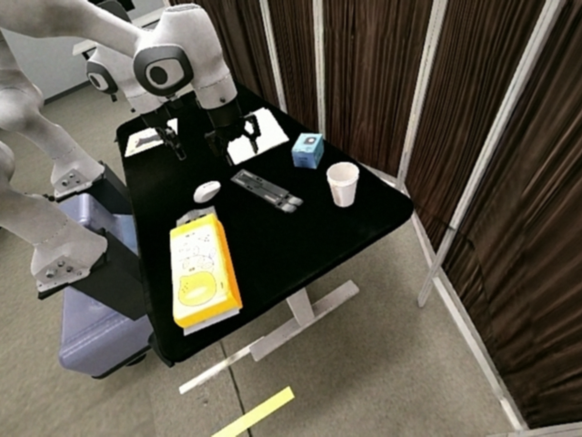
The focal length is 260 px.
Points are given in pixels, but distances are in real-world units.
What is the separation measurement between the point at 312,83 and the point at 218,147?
0.69 m

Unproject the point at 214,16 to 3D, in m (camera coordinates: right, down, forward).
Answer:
(-0.414, -1.057, 1.346)

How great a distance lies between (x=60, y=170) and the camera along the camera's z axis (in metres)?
0.98

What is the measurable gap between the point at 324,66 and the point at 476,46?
0.72m

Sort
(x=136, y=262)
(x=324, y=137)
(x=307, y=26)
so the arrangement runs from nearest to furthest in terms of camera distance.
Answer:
(x=136, y=262) → (x=307, y=26) → (x=324, y=137)

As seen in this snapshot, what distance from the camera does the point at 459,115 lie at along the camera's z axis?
0.80 meters

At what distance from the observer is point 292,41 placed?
138.9cm

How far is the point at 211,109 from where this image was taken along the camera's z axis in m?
0.57

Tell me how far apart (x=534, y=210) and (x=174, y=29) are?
74.3 cm

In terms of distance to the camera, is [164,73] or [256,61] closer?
[164,73]

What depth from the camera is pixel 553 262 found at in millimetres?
524

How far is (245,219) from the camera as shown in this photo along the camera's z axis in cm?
75.8

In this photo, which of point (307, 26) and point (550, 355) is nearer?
point (550, 355)

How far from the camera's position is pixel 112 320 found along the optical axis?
1.00m

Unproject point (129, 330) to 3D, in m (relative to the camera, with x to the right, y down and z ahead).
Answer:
(-0.667, 0.457, 1.016)

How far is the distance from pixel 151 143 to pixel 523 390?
1.52 meters

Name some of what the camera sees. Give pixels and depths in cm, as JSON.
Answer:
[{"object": "cartoon mousepad", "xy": [133, 146], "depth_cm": 119.3}, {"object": "yellow tissue pack", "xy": [203, 291], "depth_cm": 53.9}, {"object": "blue box", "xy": [305, 148], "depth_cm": 80.6}, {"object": "white wireless mouse", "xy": [208, 192], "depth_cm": 83.2}, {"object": "folded laptop stand", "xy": [258, 186], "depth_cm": 82.3}, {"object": "white paper cup", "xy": [341, 198], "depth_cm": 69.1}]

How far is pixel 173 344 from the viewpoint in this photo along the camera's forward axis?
1.831ft
